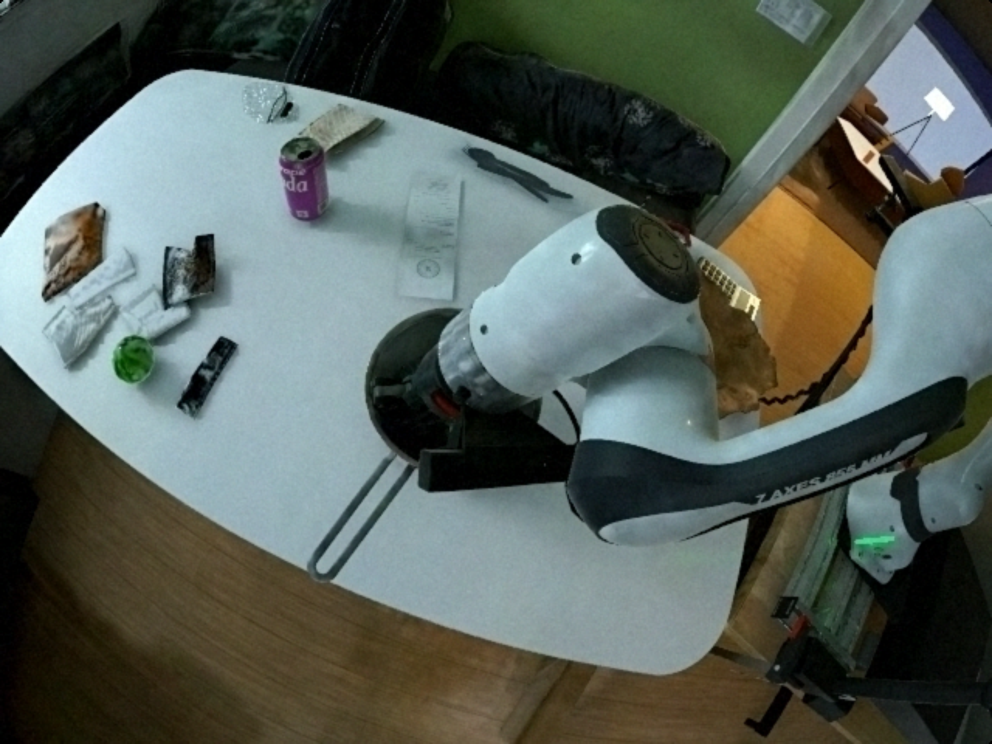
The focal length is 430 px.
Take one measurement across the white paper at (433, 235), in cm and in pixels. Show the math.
True size ≈ 8.1 cm
Endpoints: (403, 233), (457, 238)
Apparent size = sqrt((457 - 403)^2 + (238 - 233)^2) = 54 px
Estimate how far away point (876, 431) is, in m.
0.147
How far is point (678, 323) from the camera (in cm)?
22.9
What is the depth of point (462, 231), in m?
0.620
